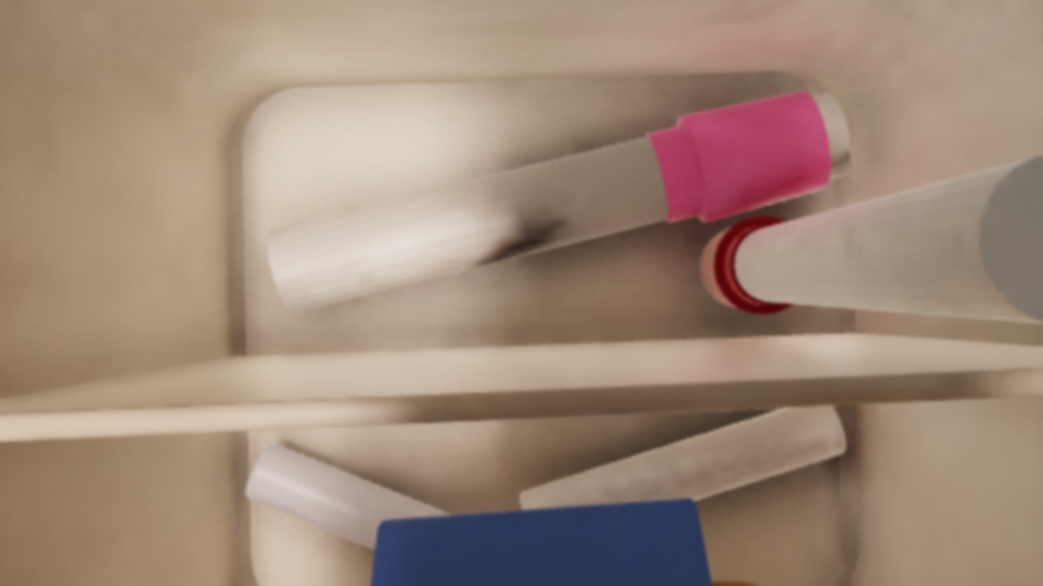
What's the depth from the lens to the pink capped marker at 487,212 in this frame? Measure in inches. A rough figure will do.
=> Around 6 inches.
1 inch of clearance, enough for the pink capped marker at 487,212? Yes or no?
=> Yes.
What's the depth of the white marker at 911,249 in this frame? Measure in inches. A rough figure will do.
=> Around 3 inches.
